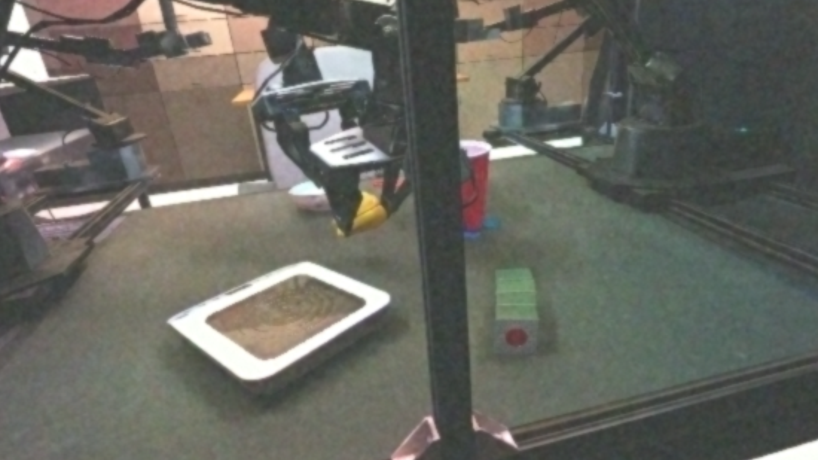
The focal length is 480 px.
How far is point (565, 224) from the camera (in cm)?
67.6
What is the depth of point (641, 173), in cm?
72.3
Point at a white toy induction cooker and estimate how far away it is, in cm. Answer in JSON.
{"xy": [266, 355], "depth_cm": 38.7}
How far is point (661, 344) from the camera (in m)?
0.415
